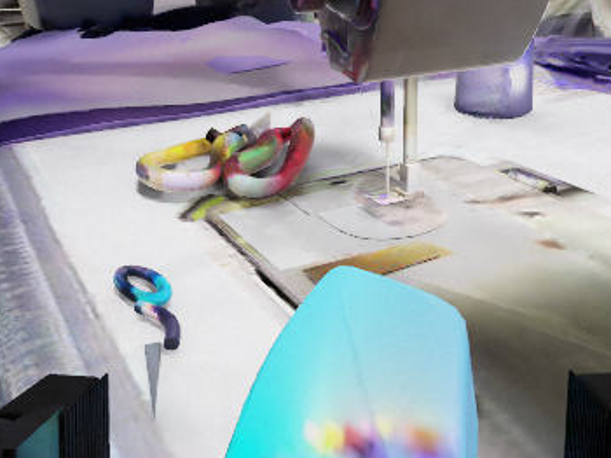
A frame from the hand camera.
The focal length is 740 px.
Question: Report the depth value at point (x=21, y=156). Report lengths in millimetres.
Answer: Close to 520 mm.

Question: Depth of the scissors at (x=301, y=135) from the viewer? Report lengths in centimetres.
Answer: Depth: 45.2 cm.

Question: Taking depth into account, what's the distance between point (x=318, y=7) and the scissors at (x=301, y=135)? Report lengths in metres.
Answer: Around 0.159 m.

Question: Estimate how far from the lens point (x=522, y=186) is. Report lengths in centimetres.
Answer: Close to 42.6 cm.

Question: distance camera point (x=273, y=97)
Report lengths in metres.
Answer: It's about 0.625 m away.

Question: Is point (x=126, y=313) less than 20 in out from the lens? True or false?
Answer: True.

